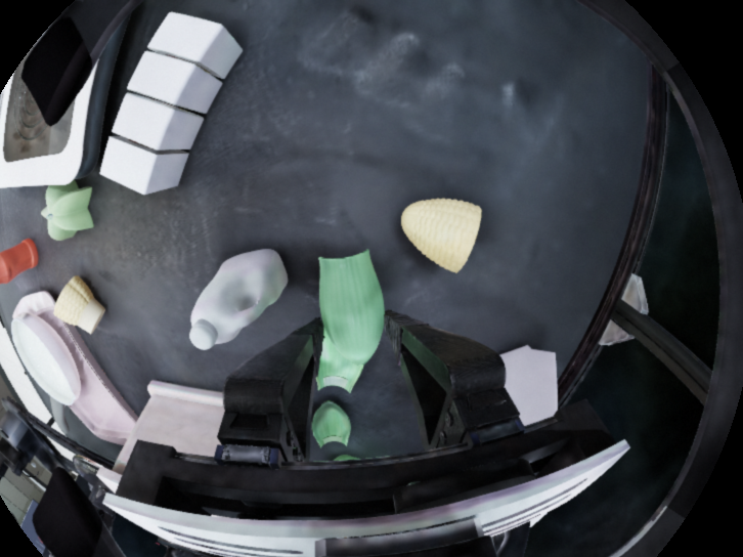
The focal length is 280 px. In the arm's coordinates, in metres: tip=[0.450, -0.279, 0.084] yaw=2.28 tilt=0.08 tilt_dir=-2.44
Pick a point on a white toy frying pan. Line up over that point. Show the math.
White toy frying pan: at (55, 368)
Where the gripper would land: (351, 298)
Error right in the picture ≈ -0.363 m
Error up in the picture ≈ -0.068 m
Picture right, in the arm's axes = (cos(yaw), sin(yaw)) = (cos(2.28), sin(2.28)) = (-0.651, 0.759)
Picture up, in the arm's axes = (-sin(yaw), cos(yaw)) = (-0.759, -0.651)
Move = error right × picture right + error up × picture up = -0.363 × (-0.651, 0.759) + (-0.068) × (-0.759, -0.651) = (0.288, -0.231) m
Target = tip + move = (0.450, -0.279) + (0.288, -0.231) = (0.738, -0.510) m
Length of the move = √(0.288² + (-0.231)²) = 0.369 m
Lined up already (within 0.02 m)? 0.369 ≥ 0.02, so no
